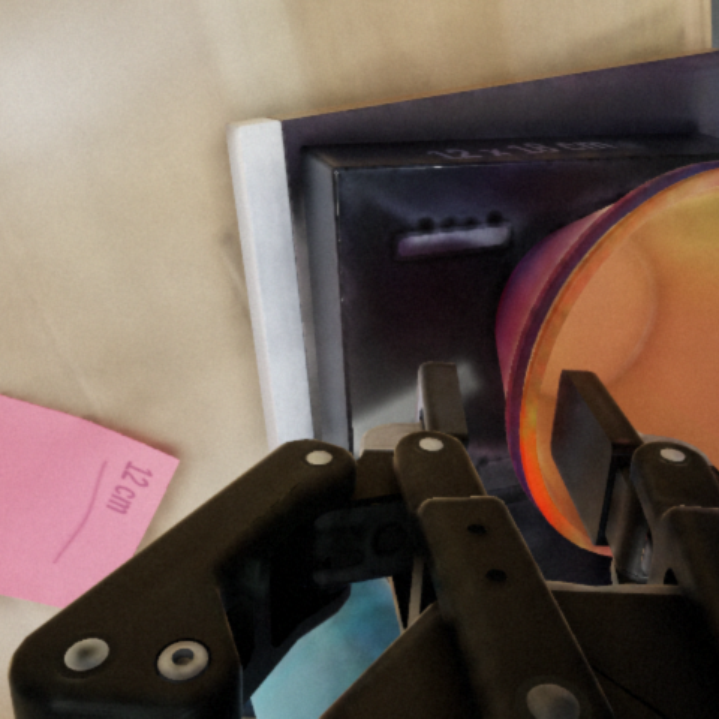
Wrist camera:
[INFO] the pink sticky note horizontal side vs hand: left
[INFO] Euclidean distance to the surface at (161, 462) from fingertips: 15.2 centimeters
[INFO] Camera frame vertical offset sign from the gripper axis for the pink sticky note: down
[INFO] remaining stroke from the jaw tips to the pink sticky note: 6.7 centimeters
